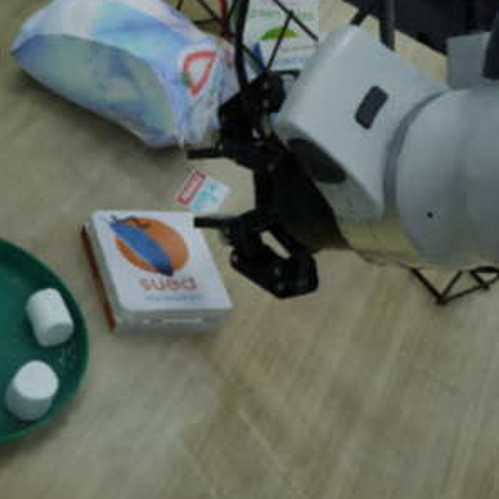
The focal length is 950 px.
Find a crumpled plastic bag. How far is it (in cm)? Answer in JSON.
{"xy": [160, 66], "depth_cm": 75.1}
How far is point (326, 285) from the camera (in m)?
0.794
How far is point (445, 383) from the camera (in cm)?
76.2
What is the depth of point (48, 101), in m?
0.840
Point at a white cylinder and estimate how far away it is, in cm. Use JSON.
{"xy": [48, 327], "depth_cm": 64.1}
